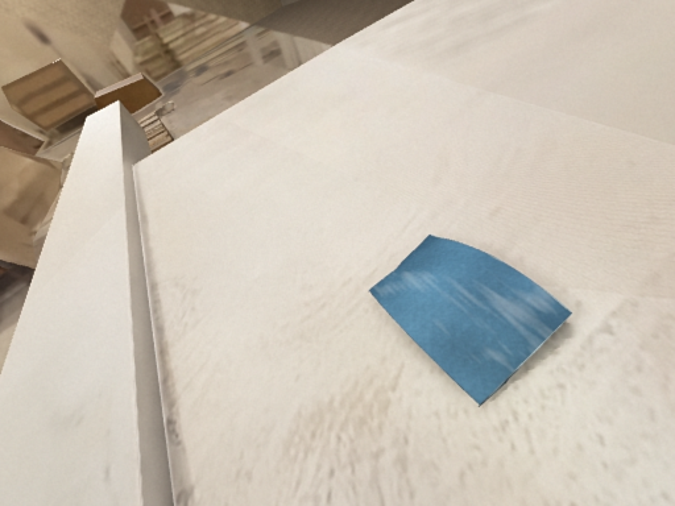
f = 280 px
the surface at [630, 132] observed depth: 0.171 m
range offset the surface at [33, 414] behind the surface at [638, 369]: 0.048 m
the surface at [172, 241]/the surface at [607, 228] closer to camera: the surface at [607, 228]
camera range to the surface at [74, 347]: 0.173 m
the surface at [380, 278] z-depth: 0.159 m
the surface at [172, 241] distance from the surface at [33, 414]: 0.140 m
